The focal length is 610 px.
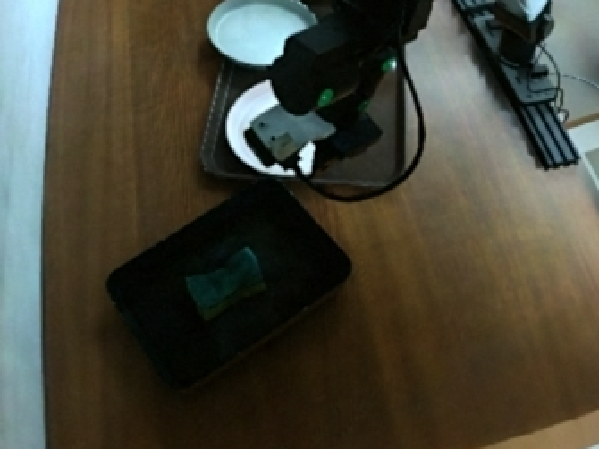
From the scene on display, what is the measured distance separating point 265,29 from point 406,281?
50.4 centimetres

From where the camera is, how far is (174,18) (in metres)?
1.042

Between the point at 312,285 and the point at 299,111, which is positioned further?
the point at 312,285

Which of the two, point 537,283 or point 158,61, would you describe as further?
point 158,61

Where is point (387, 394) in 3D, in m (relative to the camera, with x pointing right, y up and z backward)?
(0.104, -0.201, -0.696)

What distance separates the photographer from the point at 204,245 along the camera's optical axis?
796mm

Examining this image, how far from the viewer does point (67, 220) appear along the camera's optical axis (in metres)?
0.829

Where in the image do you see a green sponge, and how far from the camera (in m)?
(233,287), 0.746 m

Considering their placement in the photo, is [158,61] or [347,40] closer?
[347,40]

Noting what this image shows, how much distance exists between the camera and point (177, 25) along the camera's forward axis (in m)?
1.032

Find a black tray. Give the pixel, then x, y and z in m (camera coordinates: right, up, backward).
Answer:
[303, 285], at (0.005, -0.077, -0.764)

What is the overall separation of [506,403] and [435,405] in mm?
89

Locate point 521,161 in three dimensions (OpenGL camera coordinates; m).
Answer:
(0.330, 0.090, -0.860)

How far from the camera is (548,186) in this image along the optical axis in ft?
2.745

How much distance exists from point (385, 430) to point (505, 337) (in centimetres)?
19.2

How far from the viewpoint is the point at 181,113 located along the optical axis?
3.030 ft

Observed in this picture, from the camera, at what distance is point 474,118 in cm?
90.4

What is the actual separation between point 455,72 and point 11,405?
810 millimetres

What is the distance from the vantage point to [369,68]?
0.545 metres
